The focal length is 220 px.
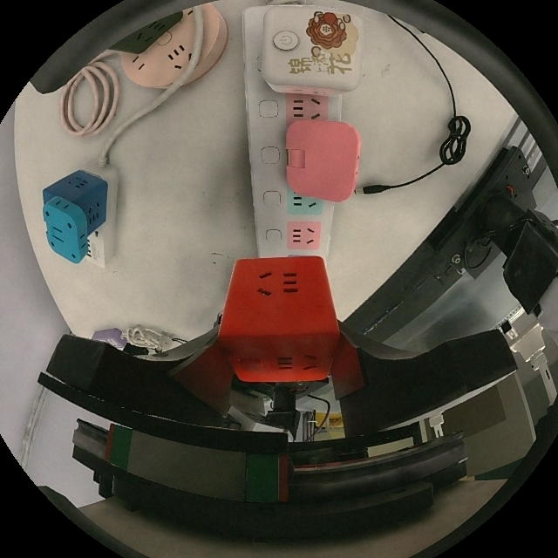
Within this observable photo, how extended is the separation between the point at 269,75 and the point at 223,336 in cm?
14.2

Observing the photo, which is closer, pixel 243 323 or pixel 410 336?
pixel 243 323

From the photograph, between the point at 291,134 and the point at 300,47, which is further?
the point at 291,134

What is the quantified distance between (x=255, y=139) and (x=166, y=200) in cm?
13.8

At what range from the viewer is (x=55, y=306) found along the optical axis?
0.47 metres

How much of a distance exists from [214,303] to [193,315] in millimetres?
63

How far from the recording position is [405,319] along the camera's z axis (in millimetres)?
361

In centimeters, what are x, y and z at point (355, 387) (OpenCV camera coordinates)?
(3.2, 4.6, 8.2)

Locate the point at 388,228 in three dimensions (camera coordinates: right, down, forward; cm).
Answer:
(13.5, -6.2, 24.3)

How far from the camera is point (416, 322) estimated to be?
0.37 metres

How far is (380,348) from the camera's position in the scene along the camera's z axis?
79mm

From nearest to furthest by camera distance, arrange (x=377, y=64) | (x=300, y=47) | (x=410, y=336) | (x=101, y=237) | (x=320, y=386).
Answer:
(x=300, y=47) → (x=377, y=64) → (x=101, y=237) → (x=410, y=336) → (x=320, y=386)

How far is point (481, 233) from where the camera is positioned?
19.2cm

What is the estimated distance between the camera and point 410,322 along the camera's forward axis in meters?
0.37

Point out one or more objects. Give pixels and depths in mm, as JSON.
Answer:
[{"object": "pink plug", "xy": [335, 161], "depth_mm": 144}, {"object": "red plug adapter", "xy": [270, 346], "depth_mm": 104}, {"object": "white plug cube", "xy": [310, 53], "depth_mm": 74}, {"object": "light blue flat plug", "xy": [63, 238], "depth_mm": 139}]

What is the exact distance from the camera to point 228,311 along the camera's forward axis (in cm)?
10.9

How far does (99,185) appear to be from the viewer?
0.548 ft

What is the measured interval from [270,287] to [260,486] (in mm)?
103
